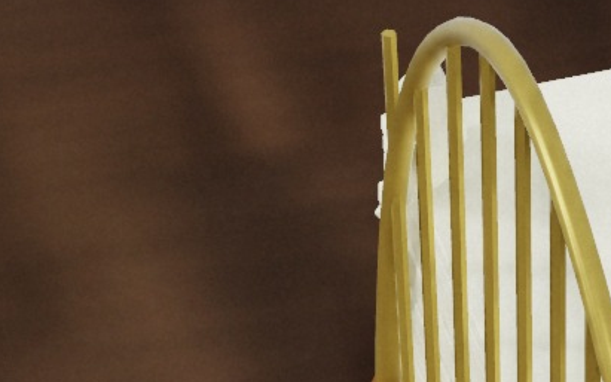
how about the point at (494, 342), is it farther than 1700 millimeters from the camera
Answer: No
What's the range from the camera to the point at (61, 179) (millimetres)? Reply in plain English.
Answer: Approximately 896 millimeters.
Can you tell how far the point at (311, 317) is from the camera (millimetres)? Reply in plain English.
Answer: The camera is 872 millimeters from the point at (311, 317).
The point at (431, 237) — depth (millimetres)? Reply in plain English.
Answer: It's about 799 millimeters away.
Please report the distance between the lens and the point at (540, 253). Report lengths in millimetres. Reply in plain English.
Answer: It's roughly 804 millimeters from the lens.
the depth at the point at (544, 72) (millimetres)? Reply in plain English.
Answer: Around 914 millimeters.
How far into the scene is the point at (579, 342), counting from the camera (millimetres)? Reply in plain English.
Answer: Approximately 790 millimeters.
